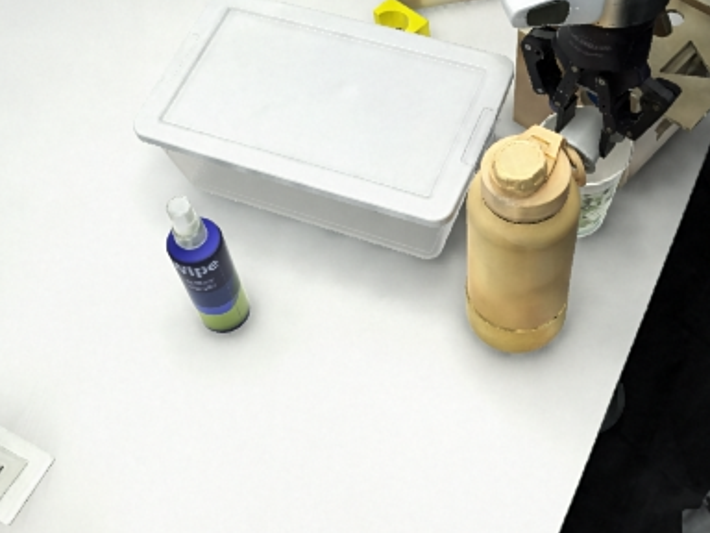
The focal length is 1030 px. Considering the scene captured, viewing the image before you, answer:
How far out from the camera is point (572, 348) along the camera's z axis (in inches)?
38.11

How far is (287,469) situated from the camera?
93.3 cm

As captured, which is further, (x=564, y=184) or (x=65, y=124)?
(x=65, y=124)

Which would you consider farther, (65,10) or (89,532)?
(65,10)

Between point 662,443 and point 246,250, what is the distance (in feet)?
2.870

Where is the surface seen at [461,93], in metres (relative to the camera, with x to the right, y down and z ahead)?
(0.101, -0.165, 0.982)

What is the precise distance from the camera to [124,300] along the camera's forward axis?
1.039 m

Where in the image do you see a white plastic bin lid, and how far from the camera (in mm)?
(376, 91), 994 mm

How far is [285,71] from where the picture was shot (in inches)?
40.09

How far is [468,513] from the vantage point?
2.948 feet

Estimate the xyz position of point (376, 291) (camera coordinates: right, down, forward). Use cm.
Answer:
(2.1, 2.5, 101.8)

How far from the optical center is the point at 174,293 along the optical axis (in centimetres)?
103.8

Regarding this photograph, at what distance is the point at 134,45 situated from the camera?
3.998 feet

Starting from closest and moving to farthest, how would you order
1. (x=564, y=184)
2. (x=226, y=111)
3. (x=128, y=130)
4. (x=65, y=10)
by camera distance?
(x=564, y=184)
(x=226, y=111)
(x=128, y=130)
(x=65, y=10)

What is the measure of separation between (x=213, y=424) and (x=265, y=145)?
26.8 centimetres

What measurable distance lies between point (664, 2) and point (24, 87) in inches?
29.87

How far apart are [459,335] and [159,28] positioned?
1.782 ft

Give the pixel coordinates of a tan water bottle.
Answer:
[511,304]

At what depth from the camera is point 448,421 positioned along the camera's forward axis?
3.093 feet
